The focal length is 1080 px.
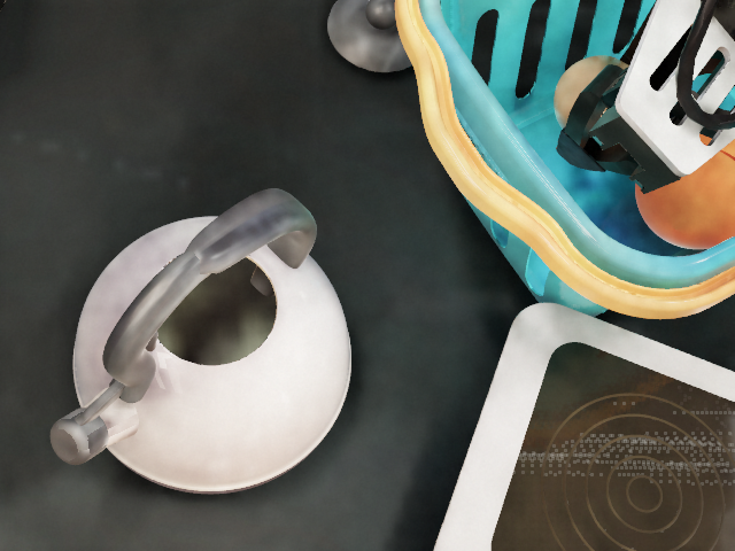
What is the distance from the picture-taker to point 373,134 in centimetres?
56.3

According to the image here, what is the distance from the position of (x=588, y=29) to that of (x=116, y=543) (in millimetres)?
373

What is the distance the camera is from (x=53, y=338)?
0.50m

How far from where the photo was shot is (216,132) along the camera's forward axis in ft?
1.81

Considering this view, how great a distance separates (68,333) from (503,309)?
0.677 ft

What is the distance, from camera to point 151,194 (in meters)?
0.53

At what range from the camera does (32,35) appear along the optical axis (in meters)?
0.56

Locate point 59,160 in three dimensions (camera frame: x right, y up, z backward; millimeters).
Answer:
(-152, 57, -535)

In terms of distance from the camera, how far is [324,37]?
0.58m

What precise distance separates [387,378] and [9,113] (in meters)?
0.23

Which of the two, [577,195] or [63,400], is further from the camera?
[577,195]

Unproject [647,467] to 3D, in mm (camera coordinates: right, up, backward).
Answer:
(120, -83, -467)

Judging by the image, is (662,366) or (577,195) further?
(577,195)

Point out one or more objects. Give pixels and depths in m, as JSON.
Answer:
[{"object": "kettle", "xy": [219, 301], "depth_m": 0.510}]

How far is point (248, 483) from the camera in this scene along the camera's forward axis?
0.47 meters

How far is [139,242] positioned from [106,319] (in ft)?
0.13

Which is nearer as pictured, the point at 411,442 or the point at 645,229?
the point at 411,442

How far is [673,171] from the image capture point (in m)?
0.41
